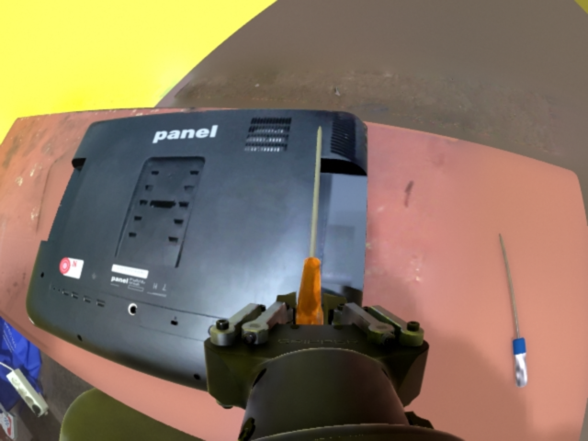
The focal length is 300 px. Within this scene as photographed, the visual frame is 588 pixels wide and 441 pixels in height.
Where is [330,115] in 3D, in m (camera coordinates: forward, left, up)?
(0.350, -0.044, 0.127)

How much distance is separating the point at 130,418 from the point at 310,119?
2.007 feet

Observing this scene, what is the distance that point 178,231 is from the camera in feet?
1.025

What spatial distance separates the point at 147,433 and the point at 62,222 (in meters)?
0.410

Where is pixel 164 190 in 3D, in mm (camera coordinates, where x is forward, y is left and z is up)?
(341, 155, 36)

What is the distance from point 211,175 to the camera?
33.1 centimetres

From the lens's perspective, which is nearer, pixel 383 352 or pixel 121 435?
pixel 383 352

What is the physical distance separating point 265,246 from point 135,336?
6.59 inches

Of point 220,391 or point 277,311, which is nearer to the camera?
point 220,391

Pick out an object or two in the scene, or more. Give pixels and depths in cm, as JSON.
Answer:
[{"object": "white power strip", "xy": [16, 383], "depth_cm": 62.4}, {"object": "silver handled screwdriver", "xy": [521, 357], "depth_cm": 24.3}, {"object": "orange handled screwdriver", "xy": [312, 309], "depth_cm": 20.8}]

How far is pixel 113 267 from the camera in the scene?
0.986 ft

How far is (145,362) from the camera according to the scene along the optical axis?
265 mm

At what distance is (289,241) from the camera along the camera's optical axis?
0.292 metres

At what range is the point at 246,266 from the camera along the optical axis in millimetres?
286

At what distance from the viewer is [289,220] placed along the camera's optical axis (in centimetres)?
30.1

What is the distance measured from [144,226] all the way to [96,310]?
0.114 metres

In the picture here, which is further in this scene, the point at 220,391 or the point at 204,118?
the point at 204,118

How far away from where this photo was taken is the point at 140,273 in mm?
294
